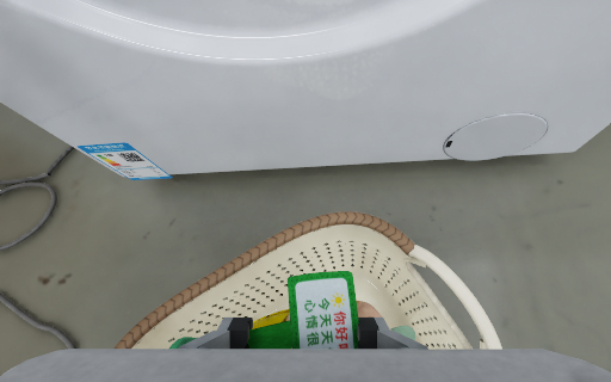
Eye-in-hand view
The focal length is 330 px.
What is the direct line distance between the grey cable at (x=10, y=245) and the filter cover at (x=499, y=134)?
[A] 685 millimeters
[B] 79 millimeters
[C] 333 millimeters
[D] 162 millimeters
A
What's the distance to the grey cable at (x=10, y=245) from the camera position?
[A] 112 millimeters
[B] 53 millimeters
[C] 499 millimeters
[D] 237 millimeters
C
What is the Euclidean distance between the surface at (x=282, y=186) and the surface at (x=579, y=97)?
[A] 615 millimeters
[B] 187 millimeters
[C] 339 millimeters
C
